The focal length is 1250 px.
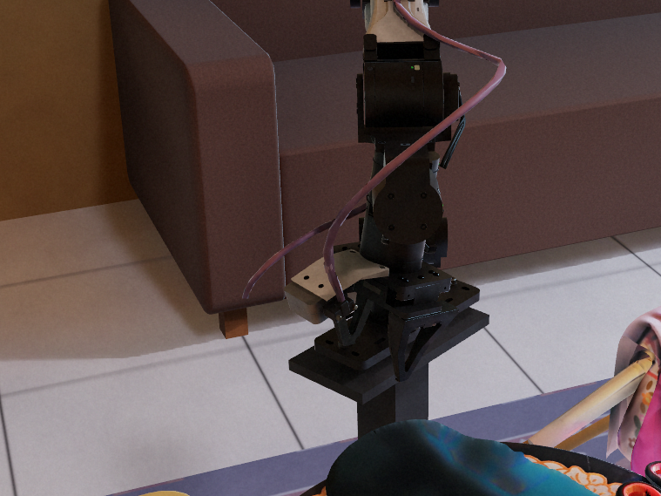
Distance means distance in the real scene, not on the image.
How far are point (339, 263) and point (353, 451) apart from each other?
188 millimetres

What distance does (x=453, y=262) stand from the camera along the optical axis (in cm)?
276.9

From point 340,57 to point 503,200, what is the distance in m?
0.597

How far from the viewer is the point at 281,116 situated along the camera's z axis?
8.876 feet

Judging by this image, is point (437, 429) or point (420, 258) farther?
point (437, 429)

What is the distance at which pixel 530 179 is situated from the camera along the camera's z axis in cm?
274.9

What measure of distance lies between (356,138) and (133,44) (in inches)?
23.26

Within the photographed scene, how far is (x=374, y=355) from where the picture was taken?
4.084ft

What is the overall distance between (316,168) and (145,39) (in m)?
0.475

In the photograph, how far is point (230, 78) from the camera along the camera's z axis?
7.870ft

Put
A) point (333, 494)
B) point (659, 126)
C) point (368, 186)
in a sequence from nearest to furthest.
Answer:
1. point (368, 186)
2. point (333, 494)
3. point (659, 126)

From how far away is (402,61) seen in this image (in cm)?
106.2

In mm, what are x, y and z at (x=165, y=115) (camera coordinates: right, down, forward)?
(-342, -274, 2626)

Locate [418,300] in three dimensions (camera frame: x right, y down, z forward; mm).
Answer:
(77, 46, 1090)

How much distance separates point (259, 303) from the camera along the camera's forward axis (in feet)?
8.657

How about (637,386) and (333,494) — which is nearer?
(333,494)

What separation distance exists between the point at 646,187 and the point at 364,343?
5.797ft

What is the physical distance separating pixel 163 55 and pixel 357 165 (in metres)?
0.446

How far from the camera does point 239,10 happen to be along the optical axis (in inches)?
116.73

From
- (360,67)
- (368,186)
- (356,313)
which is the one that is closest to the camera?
(368,186)

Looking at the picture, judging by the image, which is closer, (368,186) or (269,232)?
(368,186)

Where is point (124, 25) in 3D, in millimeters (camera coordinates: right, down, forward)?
(-464, -503, 2883)

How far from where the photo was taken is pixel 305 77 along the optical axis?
294.0 cm
